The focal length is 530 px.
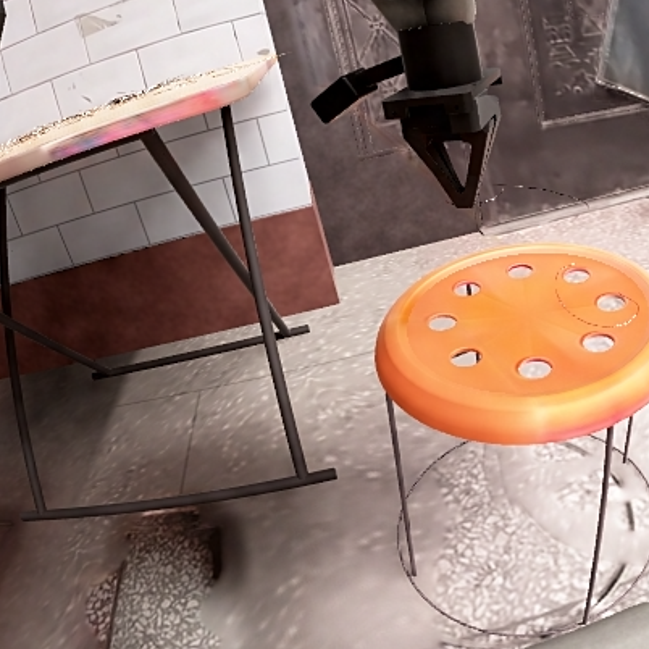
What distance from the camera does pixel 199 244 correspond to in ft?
3.707

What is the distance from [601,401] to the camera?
13.33 inches

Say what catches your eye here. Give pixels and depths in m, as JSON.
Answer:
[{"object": "orange stool", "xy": [449, 404], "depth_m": 0.385}]

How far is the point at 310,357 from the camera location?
1.069 metres

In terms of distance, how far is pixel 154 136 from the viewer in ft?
1.588

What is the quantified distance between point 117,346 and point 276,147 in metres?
0.632

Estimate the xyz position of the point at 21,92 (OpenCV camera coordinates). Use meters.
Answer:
(-0.666, -0.470, 0.933)

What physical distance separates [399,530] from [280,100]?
812 mm

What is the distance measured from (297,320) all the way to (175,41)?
0.663 metres

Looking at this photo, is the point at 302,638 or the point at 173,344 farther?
the point at 173,344

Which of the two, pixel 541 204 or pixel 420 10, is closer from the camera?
pixel 420 10

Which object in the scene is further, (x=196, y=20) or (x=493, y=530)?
(x=196, y=20)

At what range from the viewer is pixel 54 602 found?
0.657 meters

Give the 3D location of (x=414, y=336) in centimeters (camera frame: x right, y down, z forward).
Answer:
(8.0, 1.1, 47.1)

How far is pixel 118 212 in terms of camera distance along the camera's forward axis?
1.088 meters

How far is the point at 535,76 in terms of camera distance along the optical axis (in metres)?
1.160

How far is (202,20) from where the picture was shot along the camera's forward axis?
893mm

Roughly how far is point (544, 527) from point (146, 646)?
1.756ft
